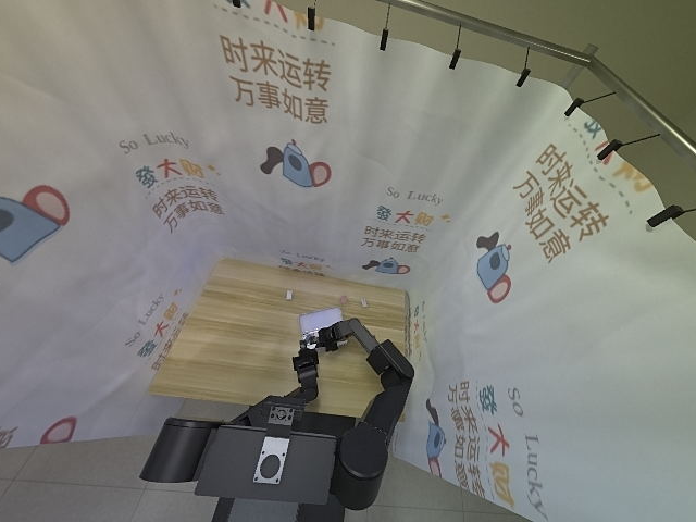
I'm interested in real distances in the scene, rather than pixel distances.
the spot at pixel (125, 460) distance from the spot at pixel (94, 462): 0.14 m.
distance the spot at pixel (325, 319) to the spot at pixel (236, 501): 0.69 m.
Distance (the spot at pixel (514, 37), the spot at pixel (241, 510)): 1.18 m.
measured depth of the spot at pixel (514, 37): 0.46 m.
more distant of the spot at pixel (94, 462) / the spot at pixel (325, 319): The spot at pixel (94, 462).
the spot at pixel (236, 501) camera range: 0.59 m.
